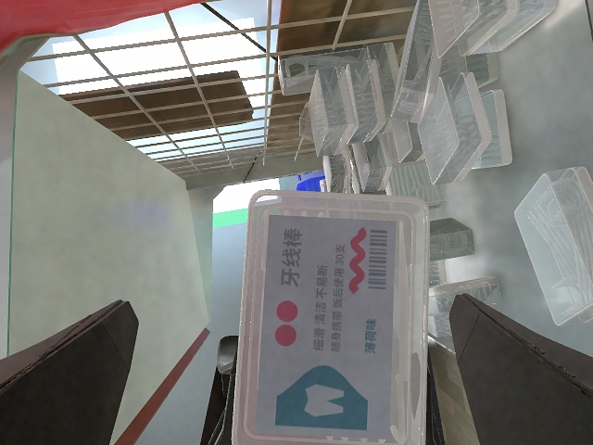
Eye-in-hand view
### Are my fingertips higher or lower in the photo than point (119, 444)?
Higher

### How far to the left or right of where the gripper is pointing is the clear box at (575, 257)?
15.0 cm to the right

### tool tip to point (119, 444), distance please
Approx. 43.9 cm

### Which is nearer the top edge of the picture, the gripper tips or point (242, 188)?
Point (242, 188)

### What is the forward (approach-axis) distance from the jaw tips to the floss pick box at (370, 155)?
Approx. 33.4 cm

